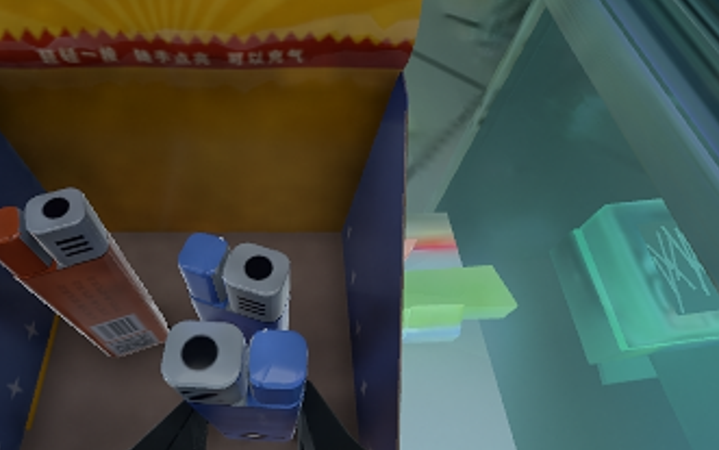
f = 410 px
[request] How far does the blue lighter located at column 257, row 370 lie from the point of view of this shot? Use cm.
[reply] 6.3
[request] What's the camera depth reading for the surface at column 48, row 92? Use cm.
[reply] 11.7
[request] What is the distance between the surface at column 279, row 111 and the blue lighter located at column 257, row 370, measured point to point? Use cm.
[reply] 9.5
